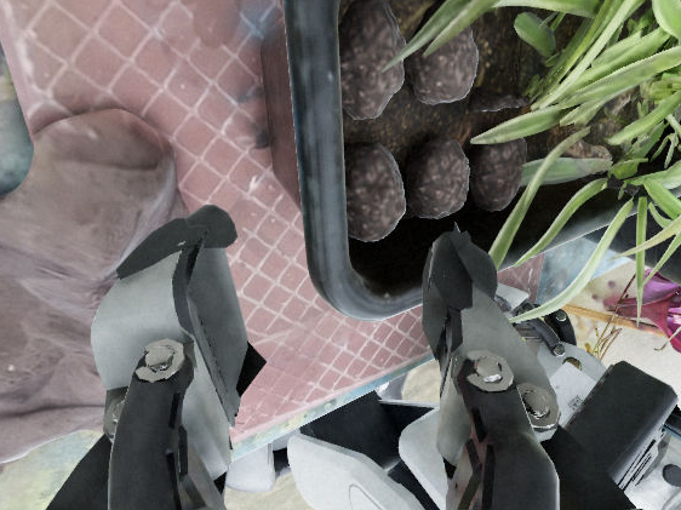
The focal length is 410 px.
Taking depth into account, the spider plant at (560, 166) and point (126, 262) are 268 mm apart.
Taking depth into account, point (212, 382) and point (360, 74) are 151 mm apart.
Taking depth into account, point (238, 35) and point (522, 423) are 270 mm apart.
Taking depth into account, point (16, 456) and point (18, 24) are 280 mm apart.
